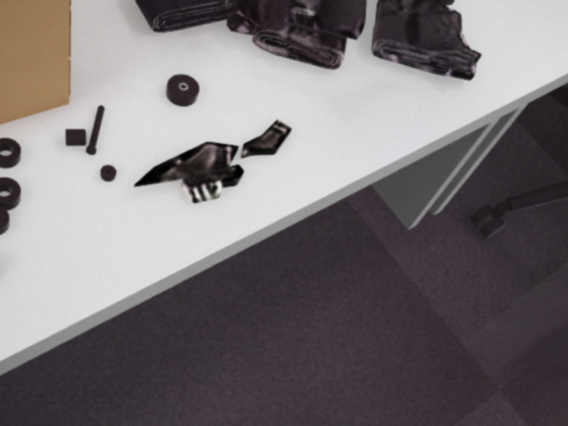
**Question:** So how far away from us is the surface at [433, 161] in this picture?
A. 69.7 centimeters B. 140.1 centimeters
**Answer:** B

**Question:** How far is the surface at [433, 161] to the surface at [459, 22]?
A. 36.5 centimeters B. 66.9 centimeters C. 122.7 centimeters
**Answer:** B

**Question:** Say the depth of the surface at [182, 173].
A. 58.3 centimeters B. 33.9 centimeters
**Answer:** A

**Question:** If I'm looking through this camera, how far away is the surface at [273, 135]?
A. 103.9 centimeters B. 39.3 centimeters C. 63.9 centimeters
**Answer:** C

